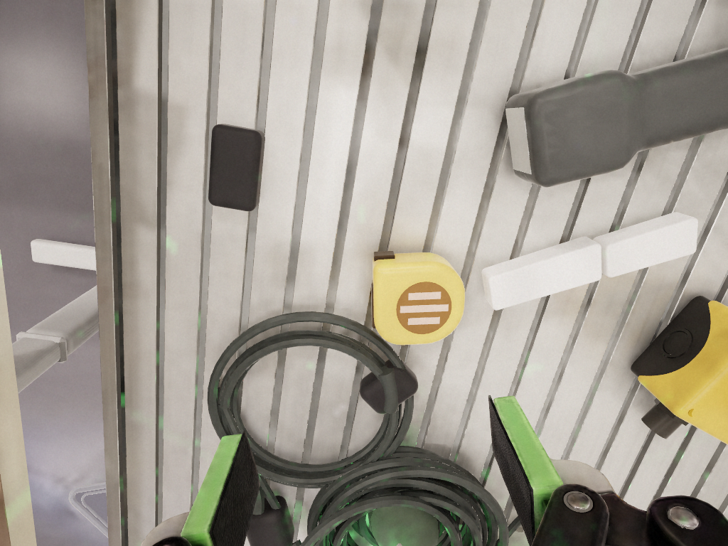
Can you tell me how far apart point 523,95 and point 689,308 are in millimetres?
198

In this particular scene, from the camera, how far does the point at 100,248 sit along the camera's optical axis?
29.8 cm

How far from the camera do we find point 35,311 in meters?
1.137

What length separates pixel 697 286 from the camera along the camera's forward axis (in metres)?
0.306

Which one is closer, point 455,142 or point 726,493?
point 455,142

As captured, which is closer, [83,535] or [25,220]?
[25,220]

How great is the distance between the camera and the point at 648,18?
0.819 feet

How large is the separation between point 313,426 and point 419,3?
30.7cm

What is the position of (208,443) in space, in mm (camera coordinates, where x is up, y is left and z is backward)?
(-138, 126, -355)

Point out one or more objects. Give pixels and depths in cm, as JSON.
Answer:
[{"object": "tape measure", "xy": [424, 303], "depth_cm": 27.3}]

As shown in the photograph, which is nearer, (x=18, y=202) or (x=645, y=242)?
(x=645, y=242)

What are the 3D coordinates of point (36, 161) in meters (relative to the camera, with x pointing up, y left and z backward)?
(0.257, 0.756, -1.010)

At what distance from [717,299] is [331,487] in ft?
1.037

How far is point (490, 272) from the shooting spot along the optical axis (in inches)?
11.28

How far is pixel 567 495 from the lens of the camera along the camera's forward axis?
0.098m

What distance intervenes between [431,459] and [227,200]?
24.6 centimetres

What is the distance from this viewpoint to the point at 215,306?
31.3 centimetres

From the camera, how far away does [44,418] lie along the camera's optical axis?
1250 millimetres
